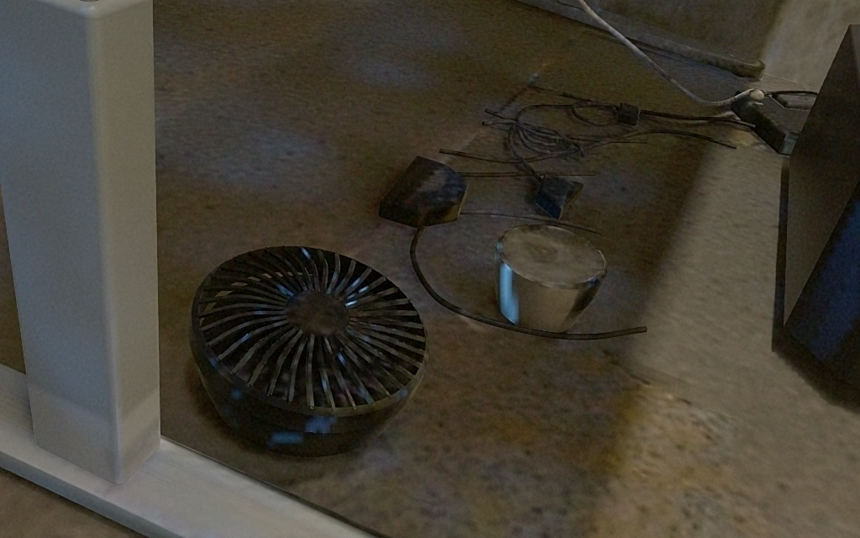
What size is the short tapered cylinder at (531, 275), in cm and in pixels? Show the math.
True span ≈ 11.2 cm
Opposite edges: (493, 269), (601, 287)
Apparent span = √((601 - 493)² + (287 - 269)²) = 109 px
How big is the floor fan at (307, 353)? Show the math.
True span ≈ 19.6 cm
Opposite edges: (190, 312), (415, 391)
Apparent span = √((415 - 190)² + (391 - 312)²) = 238 px
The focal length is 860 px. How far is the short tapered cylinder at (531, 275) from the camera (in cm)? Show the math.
Distance = focal length · true span / apparent span = 860 · 11.2 / 109 = 88.4 cm
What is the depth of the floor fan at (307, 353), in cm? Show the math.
Distance = focal length · true span / apparent span = 860 · 19.6 / 238 = 70.8 cm
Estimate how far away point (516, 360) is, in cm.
87.0
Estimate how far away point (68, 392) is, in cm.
59.1
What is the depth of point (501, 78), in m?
1.479
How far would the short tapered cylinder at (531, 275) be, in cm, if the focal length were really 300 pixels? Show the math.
Distance = focal length · true span / apparent span = 300 · 11.2 / 109 = 30.8 cm
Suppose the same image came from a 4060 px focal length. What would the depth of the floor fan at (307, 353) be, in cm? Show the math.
Distance = focal length · true span / apparent span = 4060 · 19.6 / 238 = 334.4 cm
